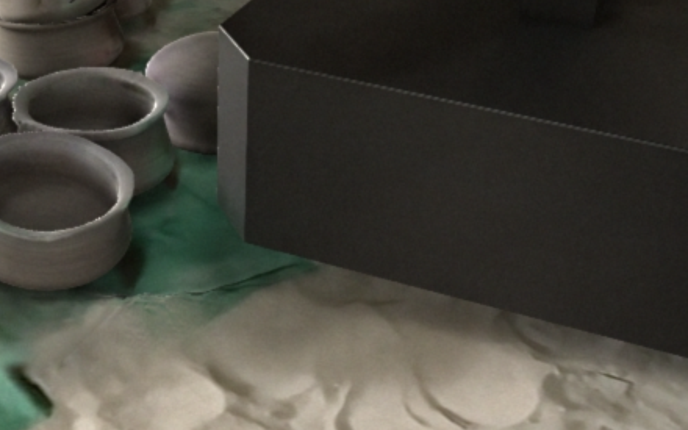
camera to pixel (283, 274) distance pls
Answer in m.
1.44 meters
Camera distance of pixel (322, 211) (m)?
1.35 meters
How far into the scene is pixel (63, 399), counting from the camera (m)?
1.26 meters
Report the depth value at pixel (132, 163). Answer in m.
1.51 meters
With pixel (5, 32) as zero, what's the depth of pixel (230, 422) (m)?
-0.50 meters
